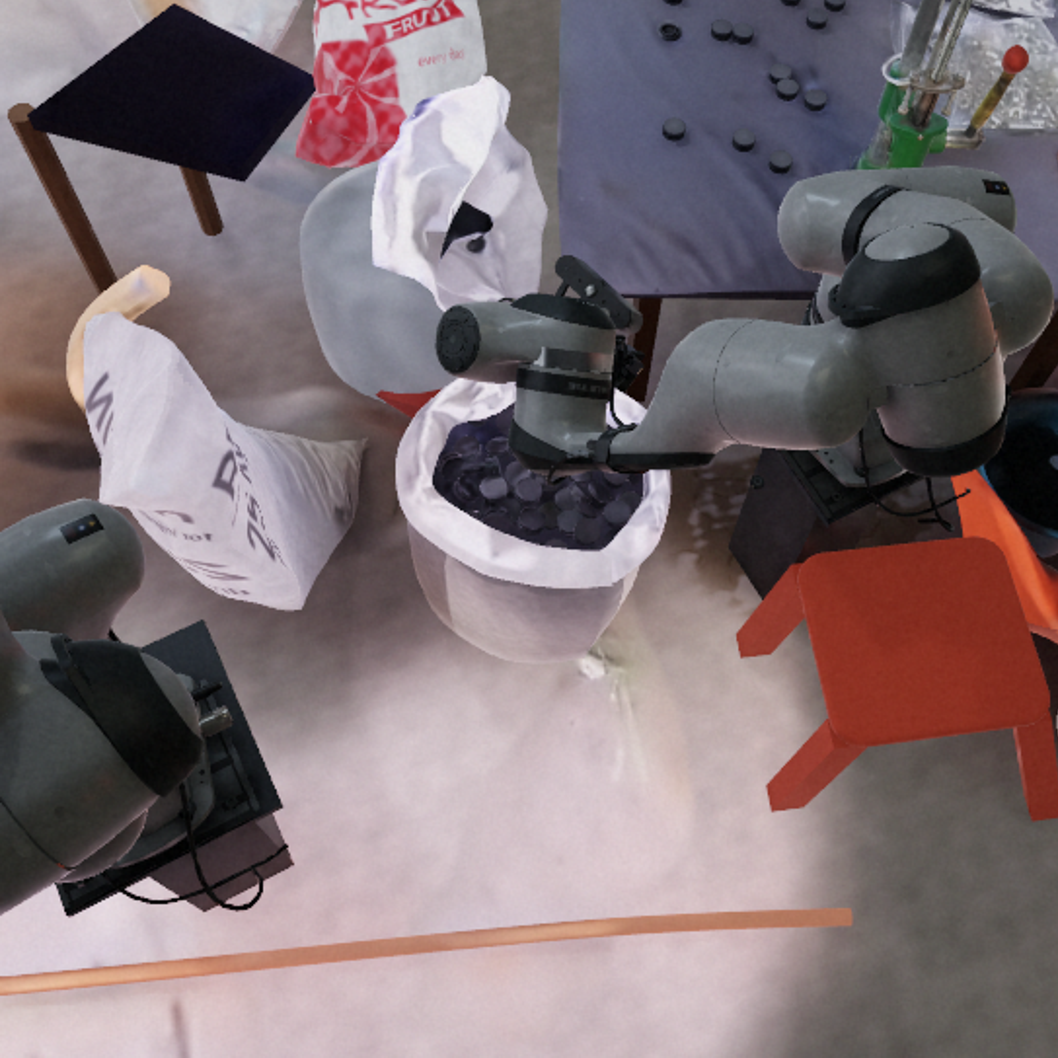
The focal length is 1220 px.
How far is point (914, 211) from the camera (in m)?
1.17
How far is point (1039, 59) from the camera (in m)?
1.92
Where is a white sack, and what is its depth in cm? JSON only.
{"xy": [439, 178], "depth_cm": 160.9}
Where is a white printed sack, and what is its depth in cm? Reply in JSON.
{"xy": [283, 517], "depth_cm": 174.2}
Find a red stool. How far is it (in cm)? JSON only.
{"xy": [951, 636], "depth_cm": 163.8}
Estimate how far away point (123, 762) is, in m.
0.73
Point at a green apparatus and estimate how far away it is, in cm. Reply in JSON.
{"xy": [912, 112], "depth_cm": 157.3}
